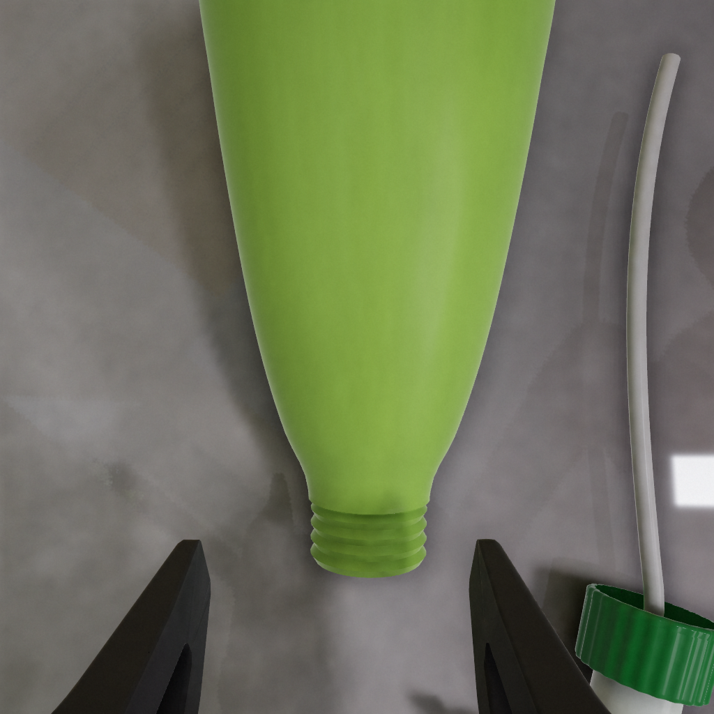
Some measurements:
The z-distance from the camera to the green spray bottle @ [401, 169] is 114 millimeters.
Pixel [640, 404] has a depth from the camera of 151 millimeters.
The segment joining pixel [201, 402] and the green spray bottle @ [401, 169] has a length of 84 millimeters.
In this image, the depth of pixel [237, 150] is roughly 125 millimeters.
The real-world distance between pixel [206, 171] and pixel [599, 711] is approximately 146 millimeters.
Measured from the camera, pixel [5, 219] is 173 millimeters away.
